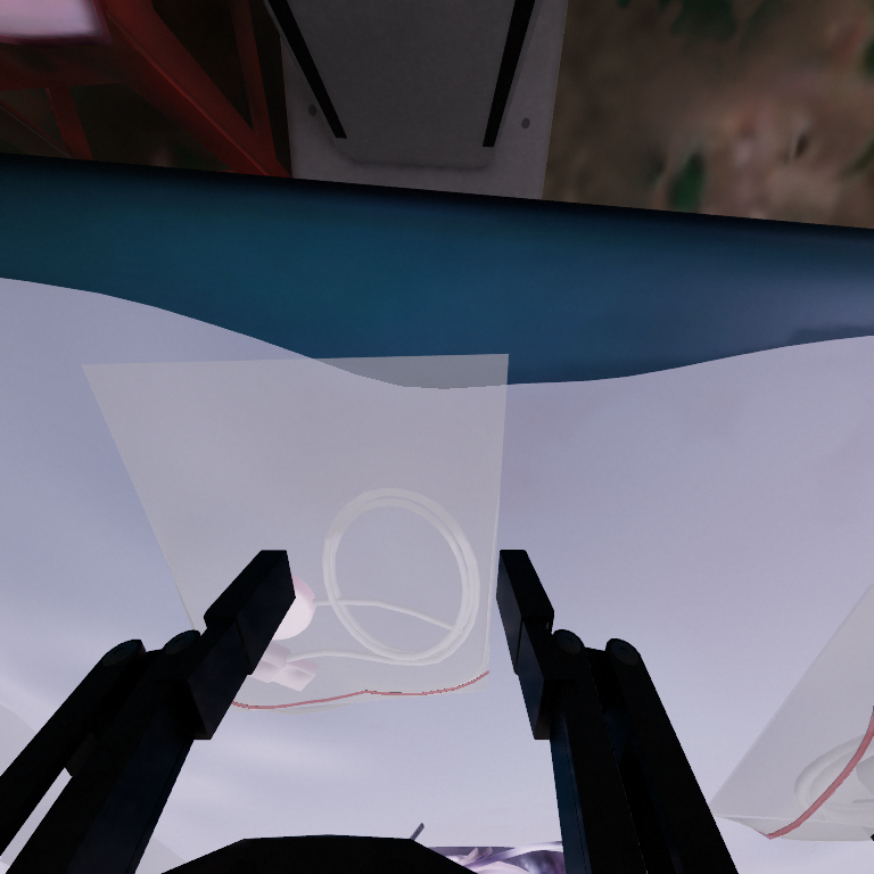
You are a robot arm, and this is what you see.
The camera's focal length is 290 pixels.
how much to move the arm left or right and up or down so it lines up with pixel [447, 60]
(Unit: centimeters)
Right: 2.2 centimetres, up: 31.7 centimetres

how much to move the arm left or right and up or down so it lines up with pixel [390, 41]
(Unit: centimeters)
Left: 2.9 centimetres, up: 32.0 centimetres

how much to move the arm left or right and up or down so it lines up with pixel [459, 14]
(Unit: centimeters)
Right: 3.0 centimetres, up: 31.7 centimetres

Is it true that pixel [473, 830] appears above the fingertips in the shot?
No

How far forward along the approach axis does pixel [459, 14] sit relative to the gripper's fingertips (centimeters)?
25.8 centimetres

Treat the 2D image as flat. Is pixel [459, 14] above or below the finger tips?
Above

